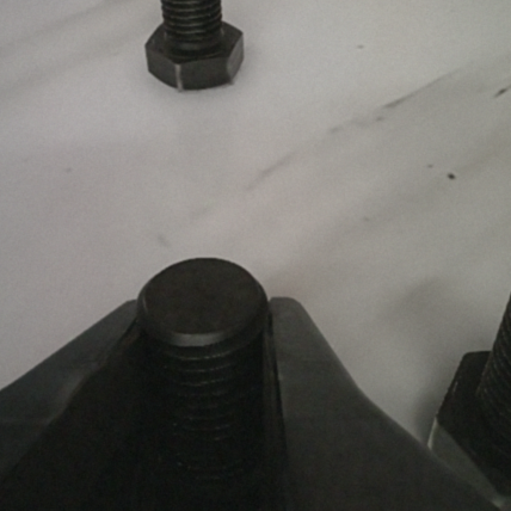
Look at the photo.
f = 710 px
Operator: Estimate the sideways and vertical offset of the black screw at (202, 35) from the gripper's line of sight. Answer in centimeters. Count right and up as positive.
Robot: (-1.0, +1.6)
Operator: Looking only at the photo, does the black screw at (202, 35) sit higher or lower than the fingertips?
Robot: higher
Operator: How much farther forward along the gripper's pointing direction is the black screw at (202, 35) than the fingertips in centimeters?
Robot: 10.5
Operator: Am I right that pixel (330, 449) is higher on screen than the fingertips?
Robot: no
